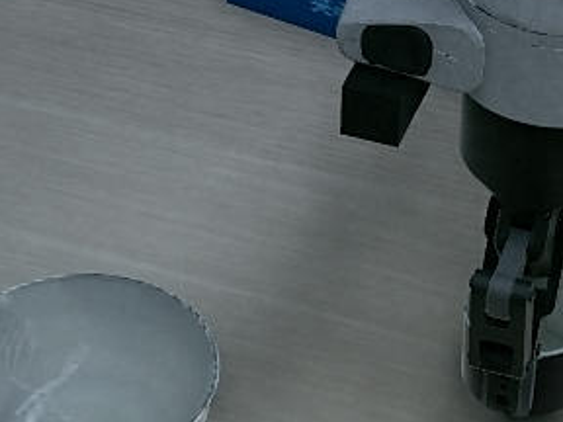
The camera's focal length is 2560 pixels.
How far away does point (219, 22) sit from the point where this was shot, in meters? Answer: Around 1.40 m
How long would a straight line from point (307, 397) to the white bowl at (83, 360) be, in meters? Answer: Around 0.10 m
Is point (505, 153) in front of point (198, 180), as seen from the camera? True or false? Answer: True
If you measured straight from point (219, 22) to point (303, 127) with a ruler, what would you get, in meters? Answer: Around 0.10 m
